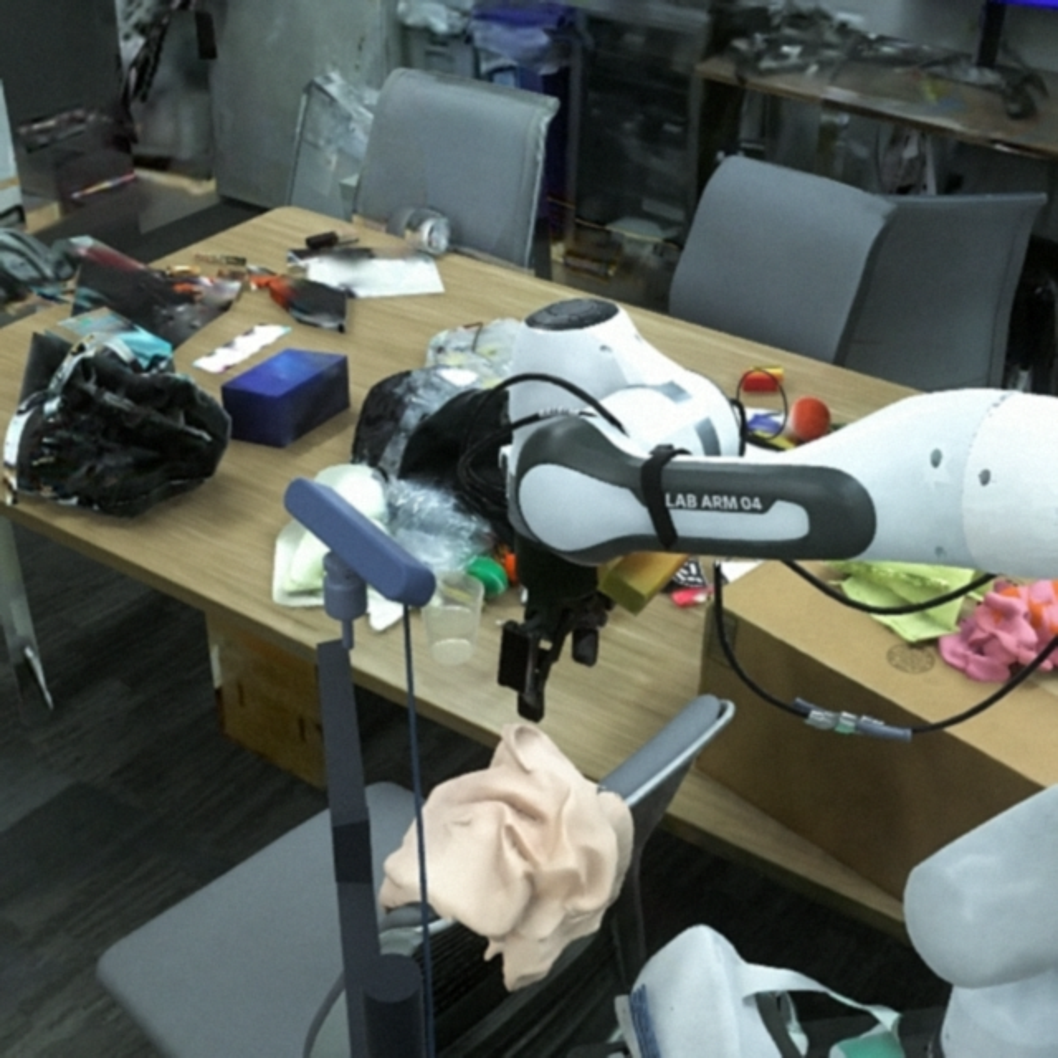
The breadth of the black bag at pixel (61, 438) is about 0.32m.
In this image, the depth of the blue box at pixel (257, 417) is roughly 2.58m.
